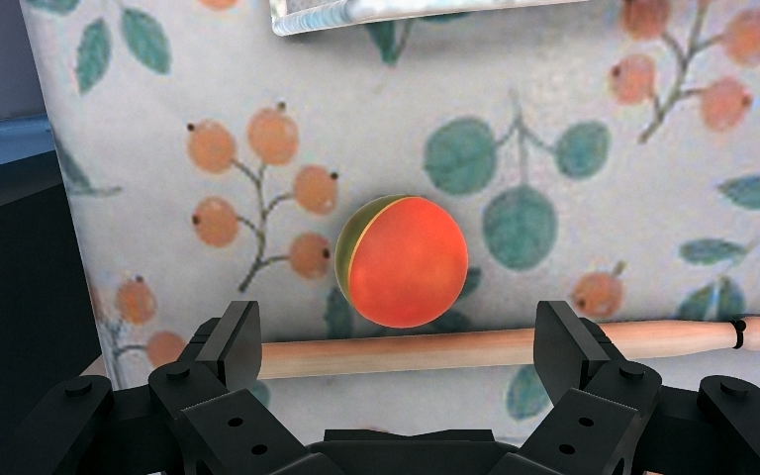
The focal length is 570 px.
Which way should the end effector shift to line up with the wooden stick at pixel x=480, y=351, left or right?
Right!
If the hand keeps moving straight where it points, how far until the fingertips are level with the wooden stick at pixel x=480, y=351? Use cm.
Looks like 5.9 cm.
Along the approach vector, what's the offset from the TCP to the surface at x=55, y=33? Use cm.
Close to 8.2 cm.
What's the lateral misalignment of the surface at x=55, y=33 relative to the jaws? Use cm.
13.3 cm left, approximately.
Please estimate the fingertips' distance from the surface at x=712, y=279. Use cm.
Roughly 15.0 cm.
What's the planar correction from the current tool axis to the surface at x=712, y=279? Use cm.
It's 13.4 cm right and 1.2 cm down in the gripper's frame.
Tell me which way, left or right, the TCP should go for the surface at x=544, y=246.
The answer is right.
